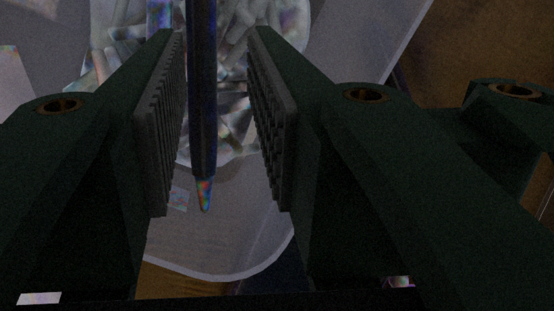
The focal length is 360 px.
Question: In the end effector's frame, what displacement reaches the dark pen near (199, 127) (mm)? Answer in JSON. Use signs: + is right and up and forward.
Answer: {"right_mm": -7, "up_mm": -28, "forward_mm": 11}

